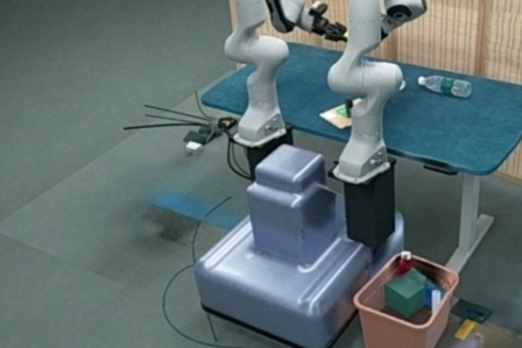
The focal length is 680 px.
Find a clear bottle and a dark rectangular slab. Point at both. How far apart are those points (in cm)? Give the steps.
Clear bottle: pixel (464, 92), depth ≈ 288.7 cm
Dark rectangular slab: pixel (460, 309), depth ≈ 290.7 cm
Gap across the image ≈ 92.2 cm
Depth gap = 290.7 − 288.7 = 2.0 cm
Straight-line distance = √(gap across the image² + depth gap²) = √(92.2² + 2.0²) = 92.2 cm
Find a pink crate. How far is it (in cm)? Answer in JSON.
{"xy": [383, 327], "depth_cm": 262.2}
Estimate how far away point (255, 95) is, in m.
2.656
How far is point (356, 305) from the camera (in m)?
2.605
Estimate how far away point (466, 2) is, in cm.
317.5
